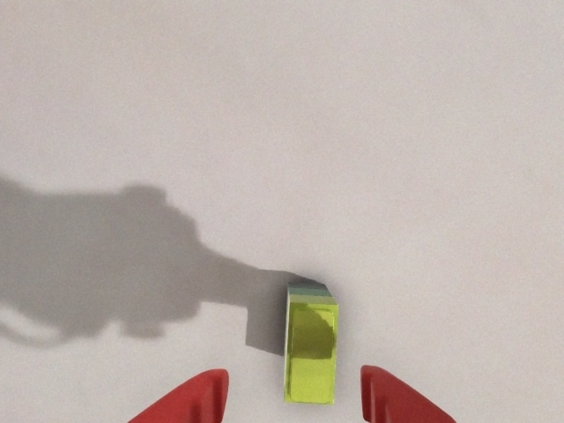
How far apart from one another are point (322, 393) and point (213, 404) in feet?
0.127

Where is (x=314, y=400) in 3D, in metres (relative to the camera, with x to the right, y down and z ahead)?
(0.010, 0.059, 0.087)

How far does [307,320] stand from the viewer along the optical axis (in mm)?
88

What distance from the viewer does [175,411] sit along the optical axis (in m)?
0.051

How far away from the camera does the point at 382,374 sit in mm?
65

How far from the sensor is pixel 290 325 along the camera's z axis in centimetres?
8.9

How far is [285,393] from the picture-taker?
0.292 feet

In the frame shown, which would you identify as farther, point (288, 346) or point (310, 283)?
point (310, 283)

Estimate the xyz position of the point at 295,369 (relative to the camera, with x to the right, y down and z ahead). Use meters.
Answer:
(0.004, 0.050, 0.087)

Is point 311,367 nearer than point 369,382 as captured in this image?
No

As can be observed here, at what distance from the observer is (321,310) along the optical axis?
88mm

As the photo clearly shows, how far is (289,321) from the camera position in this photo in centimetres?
9.0

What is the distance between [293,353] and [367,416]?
28 millimetres

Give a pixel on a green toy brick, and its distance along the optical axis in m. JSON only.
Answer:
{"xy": [315, 320], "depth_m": 0.088}

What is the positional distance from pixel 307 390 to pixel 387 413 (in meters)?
0.041

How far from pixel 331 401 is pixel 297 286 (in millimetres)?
39

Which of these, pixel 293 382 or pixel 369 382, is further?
pixel 293 382

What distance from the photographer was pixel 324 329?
88 millimetres
